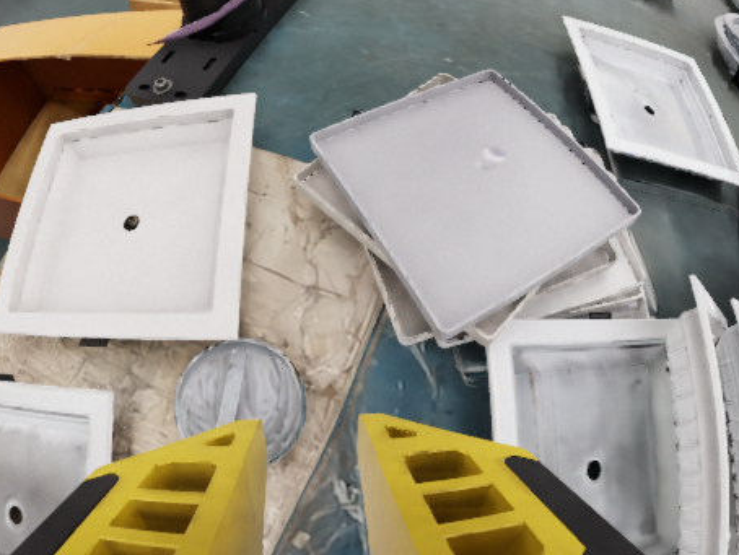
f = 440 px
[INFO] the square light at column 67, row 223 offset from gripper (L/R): left 15 centimetres
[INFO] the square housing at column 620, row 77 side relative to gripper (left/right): right
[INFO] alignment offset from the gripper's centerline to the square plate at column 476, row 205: right 8 centimetres; up 2 centimetres
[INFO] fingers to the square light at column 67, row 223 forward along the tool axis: 17 centimetres
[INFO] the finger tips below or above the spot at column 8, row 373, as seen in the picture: below
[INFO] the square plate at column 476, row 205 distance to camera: 19 centimetres
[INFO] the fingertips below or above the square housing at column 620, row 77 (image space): below
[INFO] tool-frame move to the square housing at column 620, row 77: right 26 centimetres; up 10 centimetres; forward 24 centimetres
